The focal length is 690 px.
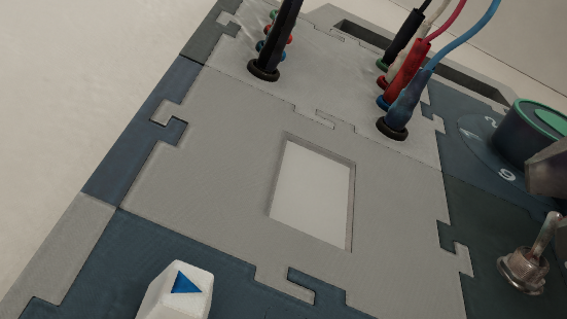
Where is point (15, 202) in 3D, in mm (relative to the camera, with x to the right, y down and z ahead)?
(-111, 18, 286)

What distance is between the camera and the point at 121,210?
0.561 feet

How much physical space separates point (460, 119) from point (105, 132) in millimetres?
177

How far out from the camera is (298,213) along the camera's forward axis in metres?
0.206

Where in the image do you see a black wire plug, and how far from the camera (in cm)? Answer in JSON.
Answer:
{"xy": [281, 33], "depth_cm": 26.2}

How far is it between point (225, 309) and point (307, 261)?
0.034 meters

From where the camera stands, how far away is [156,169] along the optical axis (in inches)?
7.54

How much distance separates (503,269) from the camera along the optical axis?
8.83 inches

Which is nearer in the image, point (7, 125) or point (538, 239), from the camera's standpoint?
point (538, 239)

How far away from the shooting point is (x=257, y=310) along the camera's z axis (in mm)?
163

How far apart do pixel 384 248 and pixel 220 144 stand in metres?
0.059

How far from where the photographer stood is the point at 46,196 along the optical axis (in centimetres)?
29.7

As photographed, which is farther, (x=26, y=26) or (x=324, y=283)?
(x=26, y=26)

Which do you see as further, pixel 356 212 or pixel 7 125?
pixel 7 125

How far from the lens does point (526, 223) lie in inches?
10.31

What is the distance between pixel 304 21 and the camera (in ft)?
1.139

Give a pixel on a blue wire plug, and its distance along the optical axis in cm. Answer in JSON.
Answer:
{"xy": [409, 97], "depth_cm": 26.9}

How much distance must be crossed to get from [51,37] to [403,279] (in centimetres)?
29.6

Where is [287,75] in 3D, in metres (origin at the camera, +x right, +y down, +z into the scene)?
(0.002, -0.034, 0.283)
